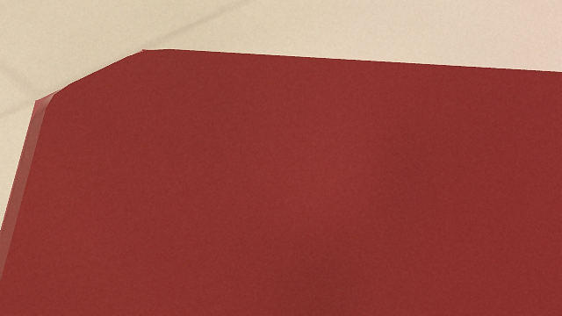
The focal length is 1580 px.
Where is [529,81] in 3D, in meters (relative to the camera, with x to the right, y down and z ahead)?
(0.070, -0.022, 0.446)

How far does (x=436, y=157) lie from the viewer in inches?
16.52

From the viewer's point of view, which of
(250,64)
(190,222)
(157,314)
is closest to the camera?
(157,314)

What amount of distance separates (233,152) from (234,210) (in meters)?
0.02

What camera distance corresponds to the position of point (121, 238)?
1.288 feet

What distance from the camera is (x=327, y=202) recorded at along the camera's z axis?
1.328ft

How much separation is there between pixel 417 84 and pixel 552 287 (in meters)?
0.08

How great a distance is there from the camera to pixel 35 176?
409 mm

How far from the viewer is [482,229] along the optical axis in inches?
15.70

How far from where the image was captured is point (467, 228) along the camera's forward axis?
0.40 m

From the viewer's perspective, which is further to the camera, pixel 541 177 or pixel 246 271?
pixel 541 177

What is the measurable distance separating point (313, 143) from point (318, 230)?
0.03 m

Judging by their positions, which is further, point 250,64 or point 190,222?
point 250,64

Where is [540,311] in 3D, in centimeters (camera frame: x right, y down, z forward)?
(6.2, 3.7, 37.8)

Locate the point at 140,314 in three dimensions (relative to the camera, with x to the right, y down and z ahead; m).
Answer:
(-0.033, 0.037, 0.373)

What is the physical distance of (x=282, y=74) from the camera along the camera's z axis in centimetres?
44.5

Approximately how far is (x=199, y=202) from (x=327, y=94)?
0.06 metres

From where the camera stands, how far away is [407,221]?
0.40 metres

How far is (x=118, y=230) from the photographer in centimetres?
39.5

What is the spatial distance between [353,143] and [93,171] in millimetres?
70

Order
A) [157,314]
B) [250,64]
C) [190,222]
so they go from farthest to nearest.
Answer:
1. [250,64]
2. [190,222]
3. [157,314]

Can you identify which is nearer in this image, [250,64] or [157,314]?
[157,314]
